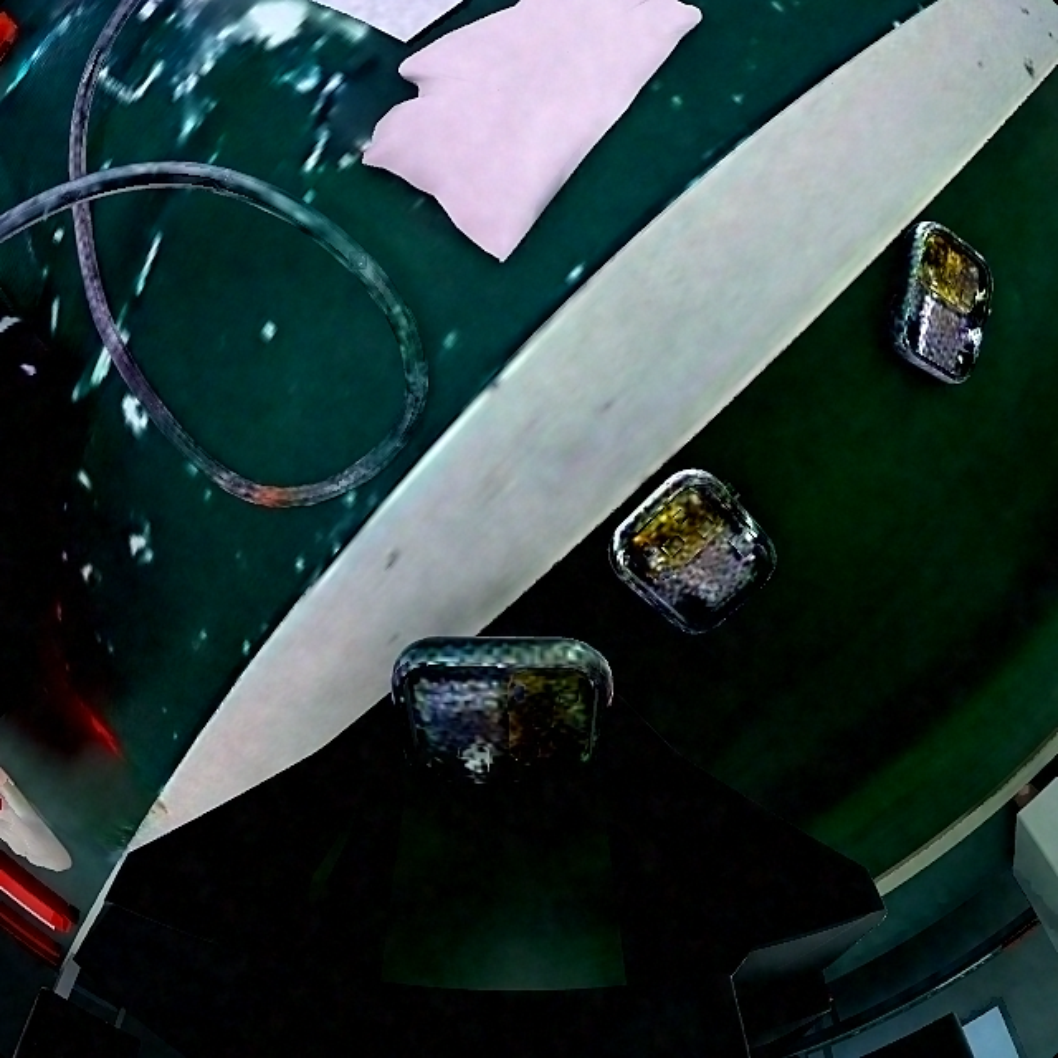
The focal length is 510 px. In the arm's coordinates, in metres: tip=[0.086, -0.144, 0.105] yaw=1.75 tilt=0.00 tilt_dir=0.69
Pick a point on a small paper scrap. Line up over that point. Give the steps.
Small paper scrap: pixel (485, 123)
Spot straight below the gripper: (506, 609)
Gap right in the image ≈ -0.005 m
Gap up in the image ≈ 0.136 m
Image right, in the arm's axes = (cos(yaw), sin(yaw)) = (cos(1.75), sin(1.75)) = (-0.178, 0.984)
Image up, in the arm's axes = (-sin(yaw), cos(yaw)) = (-0.984, -0.178)
Move = gap right × image right + gap up × image up = -0.005 × (-0.178, 0.984) + 0.136 × (-0.984, -0.178) = (-0.133, -0.029) m
Target = tip + move = (0.086, -0.144) + (-0.133, -0.029) = (-0.047, -0.173) m
Distance to move = √((-0.133)² + (-0.029)²) = 0.136 m
Already lined up (within 0.02 m)? 0.136 ≥ 0.02, so no
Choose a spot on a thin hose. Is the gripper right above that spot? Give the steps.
Thin hose: pixel (349, 480)
Spot straight below the gripper: (506, 609)
Gap right in the image ≈ -0.040 m
Gap up in the image ≈ 0.046 m
Image right, in the arm's axes = (cos(yaw), sin(yaw)) = (cos(1.75), sin(1.75)) = (-0.178, 0.984)
Image up, in the arm's axes = (-sin(yaw), cos(yaw)) = (-0.984, -0.178)
Move = gap right × image right + gap up × image up = -0.040 × (-0.178, 0.984) + 0.046 × (-0.984, -0.178) = (-0.038, -0.048) m
Target = tip + move = (0.086, -0.144) + (-0.038, -0.048) = (0.048, -0.192) m
Distance to move = √((-0.038)² + (-0.048)²) = 0.061 m
Lined up (within 0.02 m)? 0.061 ≥ 0.02, so no
